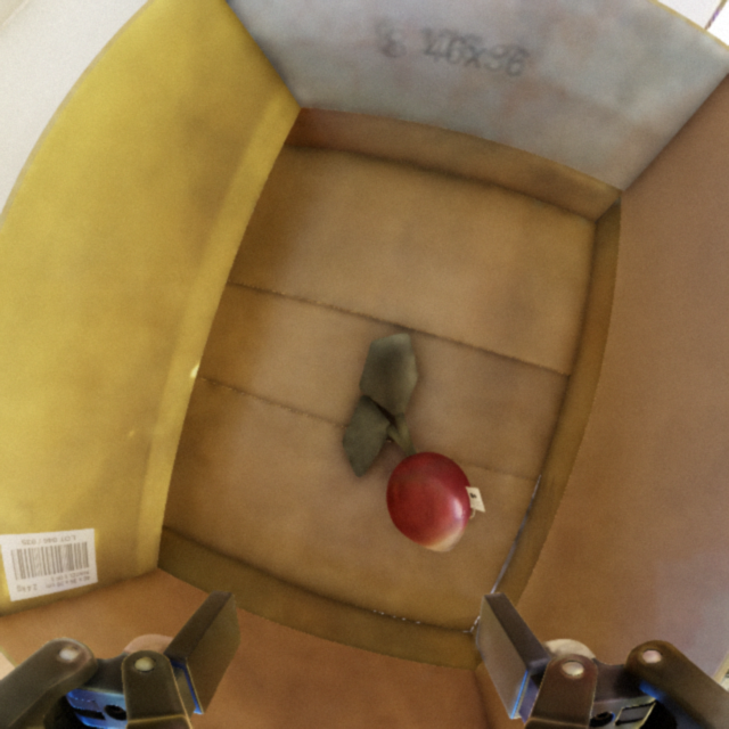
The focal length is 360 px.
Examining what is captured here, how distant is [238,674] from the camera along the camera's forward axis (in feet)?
0.557

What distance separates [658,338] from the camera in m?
0.168

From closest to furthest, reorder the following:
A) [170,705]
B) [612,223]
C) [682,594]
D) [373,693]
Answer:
[170,705] → [682,594] → [373,693] → [612,223]

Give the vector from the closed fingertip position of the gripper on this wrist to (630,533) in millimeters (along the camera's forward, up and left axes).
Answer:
(41, -10, -144)

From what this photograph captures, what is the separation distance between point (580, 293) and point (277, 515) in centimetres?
37.3

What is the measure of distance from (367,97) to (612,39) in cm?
19.6

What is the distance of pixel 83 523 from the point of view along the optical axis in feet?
0.589

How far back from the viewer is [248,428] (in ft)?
1.119

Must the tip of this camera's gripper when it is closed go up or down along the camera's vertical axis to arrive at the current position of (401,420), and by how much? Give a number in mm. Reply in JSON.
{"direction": "up", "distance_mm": 35}

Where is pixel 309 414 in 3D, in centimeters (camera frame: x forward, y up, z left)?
(33.9, -4.7, 5.2)

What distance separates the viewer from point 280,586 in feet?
1.023

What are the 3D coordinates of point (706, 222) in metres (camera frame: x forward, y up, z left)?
(0.129, 0.080, -0.193)

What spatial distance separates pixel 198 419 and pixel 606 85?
455 millimetres

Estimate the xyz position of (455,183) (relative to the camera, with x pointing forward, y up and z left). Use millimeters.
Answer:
(337, 187, -94)

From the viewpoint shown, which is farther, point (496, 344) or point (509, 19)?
point (496, 344)

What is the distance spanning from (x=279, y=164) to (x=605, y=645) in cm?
49.4

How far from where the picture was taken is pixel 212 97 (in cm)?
19.2

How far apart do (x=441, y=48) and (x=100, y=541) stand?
1.386 feet

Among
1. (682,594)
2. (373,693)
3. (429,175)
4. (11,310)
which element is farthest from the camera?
(429,175)

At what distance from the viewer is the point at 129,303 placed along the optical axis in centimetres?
19.1

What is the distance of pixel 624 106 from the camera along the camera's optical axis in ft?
0.521

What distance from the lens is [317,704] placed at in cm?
16.2

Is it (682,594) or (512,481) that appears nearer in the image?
(682,594)

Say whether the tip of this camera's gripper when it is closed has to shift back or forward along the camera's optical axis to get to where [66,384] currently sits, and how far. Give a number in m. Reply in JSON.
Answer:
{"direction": "forward", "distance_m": 0.060}

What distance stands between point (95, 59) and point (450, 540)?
0.389 meters

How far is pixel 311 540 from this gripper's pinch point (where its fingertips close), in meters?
0.247
